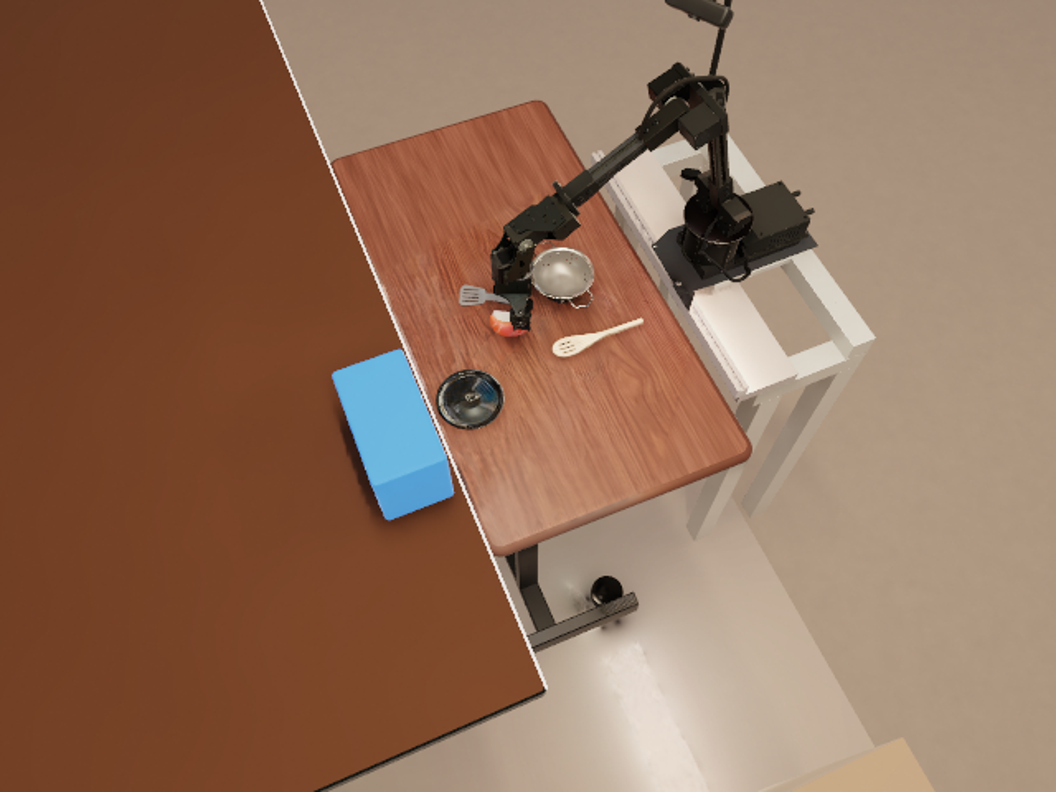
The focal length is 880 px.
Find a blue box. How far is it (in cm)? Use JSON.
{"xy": [372, 406], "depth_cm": 102.0}
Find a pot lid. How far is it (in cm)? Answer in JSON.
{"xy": [471, 390], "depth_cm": 126.3}
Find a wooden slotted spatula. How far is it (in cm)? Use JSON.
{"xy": [575, 348], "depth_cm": 129.5}
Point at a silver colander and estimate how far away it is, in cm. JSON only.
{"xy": [566, 286], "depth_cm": 134.2}
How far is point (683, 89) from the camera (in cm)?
106.2
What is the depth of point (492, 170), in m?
1.469
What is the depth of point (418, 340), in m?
1.308
